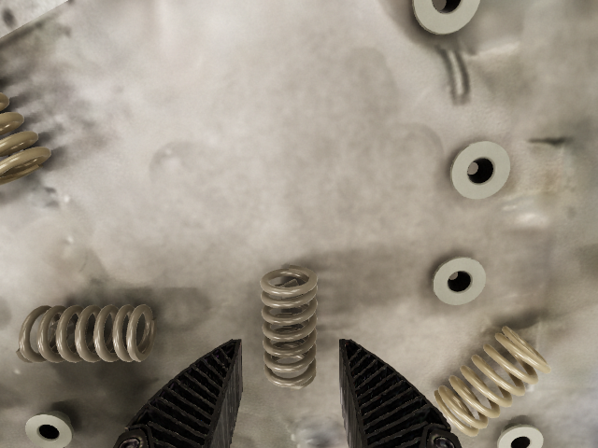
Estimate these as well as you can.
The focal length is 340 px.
The valve spring at pixel (x=283, y=339) is it farther from camera than the surface at (x=237, y=366)? yes
Identify the one closer to the camera: the surface at (x=189, y=433) or the grey spring retainer at pixel (x=465, y=283). the surface at (x=189, y=433)
Of the surface at (x=447, y=413) and the surface at (x=348, y=442), which lies nearer to the camera? the surface at (x=348, y=442)
the depth at the surface at (x=359, y=345), in inches? approximately 5.1 in
What depth would a depth sensor at the camera report for the surface at (x=468, y=159), in inches? approximately 5.7 in
How far from the camera would you say the surface at (x=401, y=421) is, in inches? approximately 3.9 in
